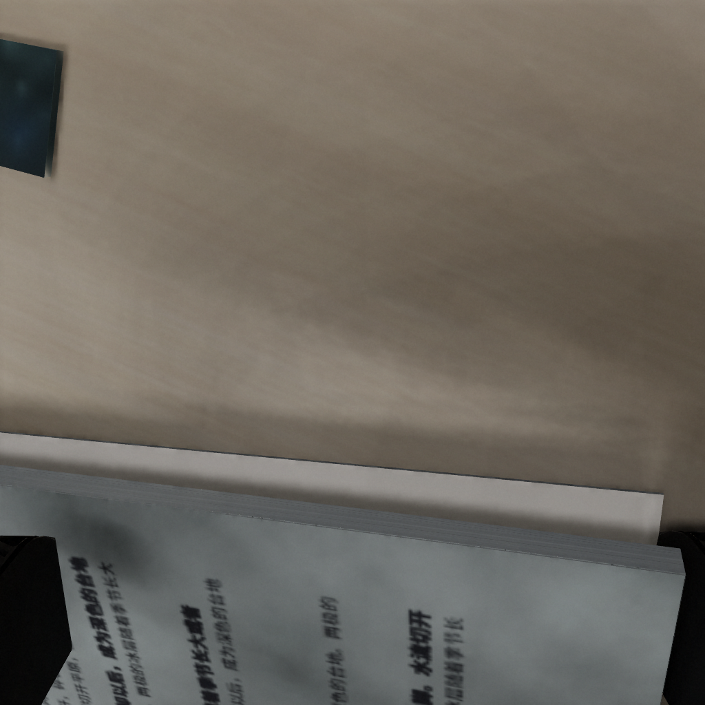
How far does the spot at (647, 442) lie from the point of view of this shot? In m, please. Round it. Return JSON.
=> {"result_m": 0.11}
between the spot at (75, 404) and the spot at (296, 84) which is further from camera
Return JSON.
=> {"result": "spot at (75, 404)"}
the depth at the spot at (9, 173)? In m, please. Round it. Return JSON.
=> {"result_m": 0.12}
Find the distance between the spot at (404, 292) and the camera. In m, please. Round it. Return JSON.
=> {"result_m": 0.11}
